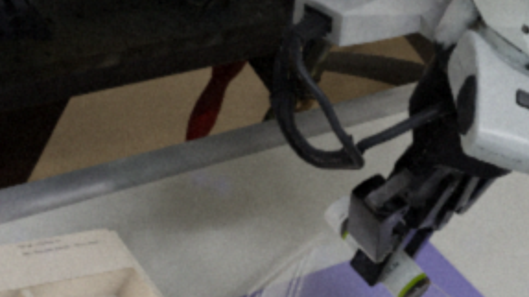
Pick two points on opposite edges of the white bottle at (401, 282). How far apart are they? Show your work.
Real size ≈ 2.3 cm
Opposite edges: (391, 293), (418, 266)
Size in pixels = √((418 - 391)² + (293 - 266)²) = 38 px
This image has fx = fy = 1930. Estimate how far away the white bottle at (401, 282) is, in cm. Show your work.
Distance from the camera = focal length × real size / size in pixels = 1930 × 2.3 / 38 = 116.8 cm
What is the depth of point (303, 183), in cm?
144.5
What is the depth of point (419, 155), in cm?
110.6
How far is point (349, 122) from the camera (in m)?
1.544
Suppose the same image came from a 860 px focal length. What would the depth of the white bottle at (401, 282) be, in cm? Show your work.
Distance from the camera = focal length × real size / size in pixels = 860 × 2.3 / 38 = 52.1 cm
